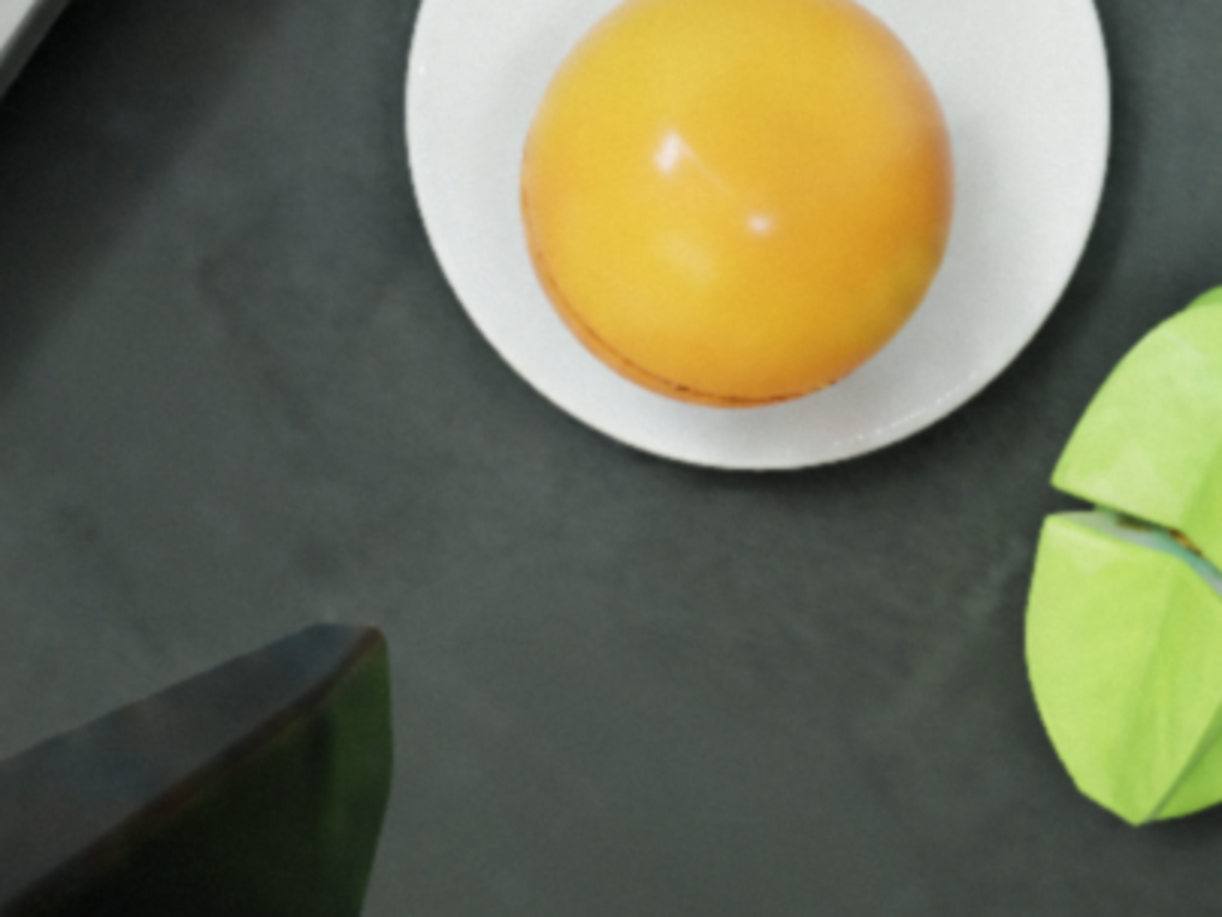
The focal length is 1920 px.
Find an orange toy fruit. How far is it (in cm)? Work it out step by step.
Location: (784, 174)
Edge pixels: (547, 82), (934, 276)
Apparent size = sqrt((934 - 547)^2 + (276 - 82)^2) = 433 px
Real size ≈ 5.4 cm
Distance = focal length * real size / apparent size = 1920 * 5.4 / 433 = 23.9 cm
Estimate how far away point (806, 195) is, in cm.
22.7
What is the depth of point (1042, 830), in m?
0.299
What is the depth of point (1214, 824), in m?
0.296
